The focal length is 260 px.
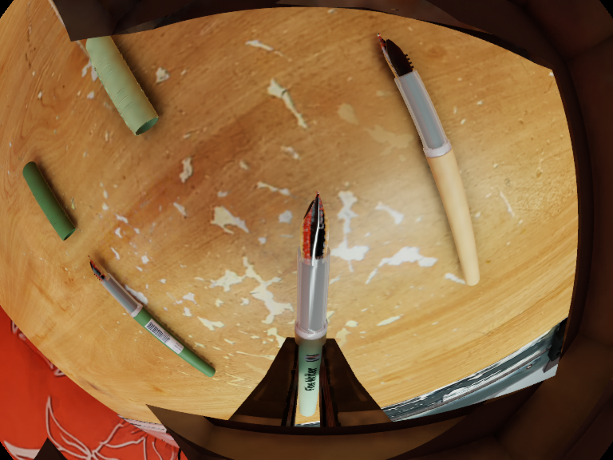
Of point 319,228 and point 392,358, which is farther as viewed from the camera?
point 392,358

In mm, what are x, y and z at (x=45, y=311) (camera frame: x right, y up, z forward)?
(-312, -97, 181)

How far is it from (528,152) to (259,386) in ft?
0.498

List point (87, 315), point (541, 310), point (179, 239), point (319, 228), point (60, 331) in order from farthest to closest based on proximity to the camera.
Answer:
1. point (60, 331)
2. point (87, 315)
3. point (541, 310)
4. point (179, 239)
5. point (319, 228)

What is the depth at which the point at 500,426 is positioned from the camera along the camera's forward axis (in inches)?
0.41

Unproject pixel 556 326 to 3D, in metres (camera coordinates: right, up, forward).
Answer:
(0.267, -0.102, 0.166)

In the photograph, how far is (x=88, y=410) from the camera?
32.4cm

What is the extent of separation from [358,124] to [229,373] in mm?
201

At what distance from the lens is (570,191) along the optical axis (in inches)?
3.80

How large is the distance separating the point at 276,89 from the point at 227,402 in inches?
10.82

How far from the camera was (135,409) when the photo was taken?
11.65 inches

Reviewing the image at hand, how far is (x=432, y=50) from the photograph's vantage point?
7.5 centimetres

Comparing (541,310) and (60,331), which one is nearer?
(541,310)

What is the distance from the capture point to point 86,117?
0.089 m

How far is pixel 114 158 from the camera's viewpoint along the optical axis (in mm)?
100

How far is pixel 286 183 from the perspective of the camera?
4.15 inches

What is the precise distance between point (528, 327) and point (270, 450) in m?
0.255
